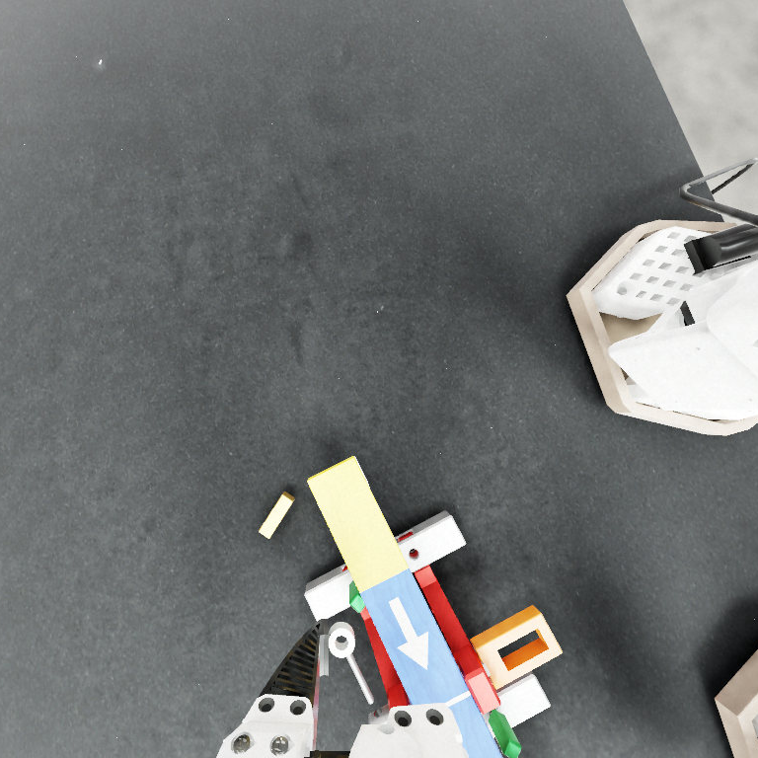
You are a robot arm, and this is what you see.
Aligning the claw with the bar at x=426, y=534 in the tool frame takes 5.9cm right and 3.9cm up.
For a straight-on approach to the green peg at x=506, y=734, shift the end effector 9.2cm right and 5.0cm down.
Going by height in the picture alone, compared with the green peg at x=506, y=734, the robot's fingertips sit higher.
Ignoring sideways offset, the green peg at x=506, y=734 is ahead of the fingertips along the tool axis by 0.8cm.
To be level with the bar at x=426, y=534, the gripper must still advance 2.0cm.
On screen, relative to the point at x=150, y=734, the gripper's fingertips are higher.
